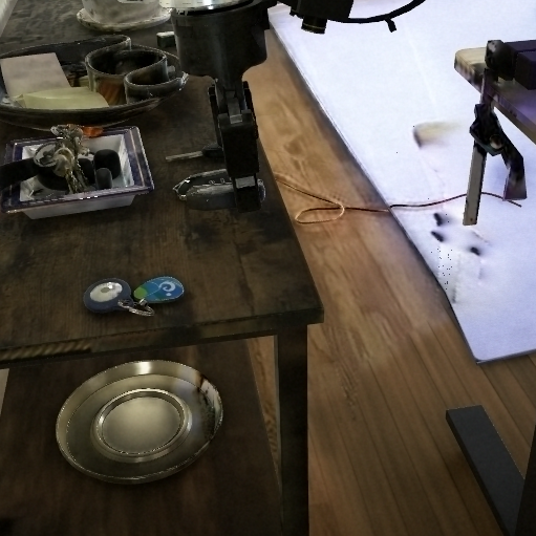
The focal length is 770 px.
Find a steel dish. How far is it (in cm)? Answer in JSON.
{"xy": [98, 435], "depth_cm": 93.9}
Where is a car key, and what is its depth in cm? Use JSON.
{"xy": [219, 193], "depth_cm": 68.1}
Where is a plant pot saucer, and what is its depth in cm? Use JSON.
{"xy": [84, 14], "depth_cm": 134.8}
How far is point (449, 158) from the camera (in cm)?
251.0
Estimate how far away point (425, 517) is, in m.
1.33
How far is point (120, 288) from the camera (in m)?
0.61
